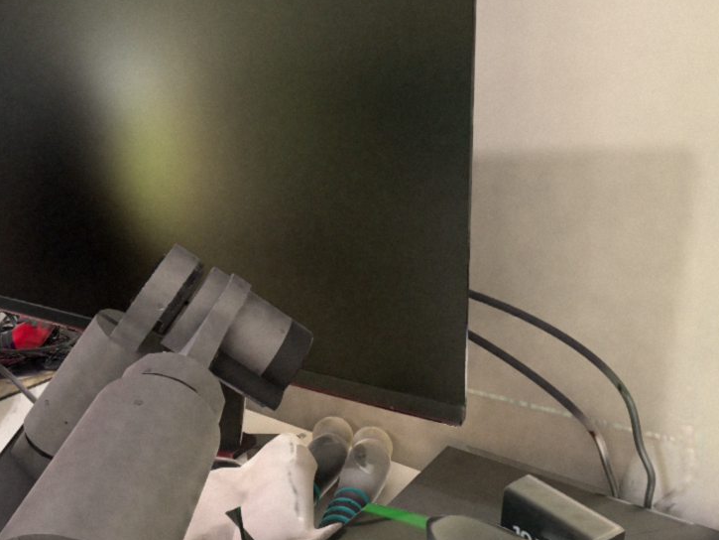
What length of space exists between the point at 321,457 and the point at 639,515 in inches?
11.84

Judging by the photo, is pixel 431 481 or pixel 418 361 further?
pixel 431 481

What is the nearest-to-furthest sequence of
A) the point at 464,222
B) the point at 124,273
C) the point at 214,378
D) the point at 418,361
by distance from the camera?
the point at 214,378 < the point at 464,222 < the point at 418,361 < the point at 124,273

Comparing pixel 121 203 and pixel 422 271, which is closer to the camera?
pixel 422 271

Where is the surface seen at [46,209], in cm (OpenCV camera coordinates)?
(-30.5, -5.8, 65.9)

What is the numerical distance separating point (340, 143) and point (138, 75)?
0.196m

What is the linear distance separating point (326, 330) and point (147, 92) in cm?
24.4

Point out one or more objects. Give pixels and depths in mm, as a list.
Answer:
- dark grey cables (565, 403): 557 mm

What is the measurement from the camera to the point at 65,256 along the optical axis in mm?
664

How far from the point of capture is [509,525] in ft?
1.597

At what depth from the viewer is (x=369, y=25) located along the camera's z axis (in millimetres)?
447

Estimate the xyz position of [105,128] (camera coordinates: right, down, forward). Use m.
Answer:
(-0.221, -0.123, 0.590)

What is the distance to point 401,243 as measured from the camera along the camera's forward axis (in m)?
0.480

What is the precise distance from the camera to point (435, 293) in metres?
0.478

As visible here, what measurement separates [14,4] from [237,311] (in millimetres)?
420

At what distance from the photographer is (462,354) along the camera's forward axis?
48.1 centimetres

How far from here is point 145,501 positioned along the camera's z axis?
239 millimetres

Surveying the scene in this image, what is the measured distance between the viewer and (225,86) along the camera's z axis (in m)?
0.516
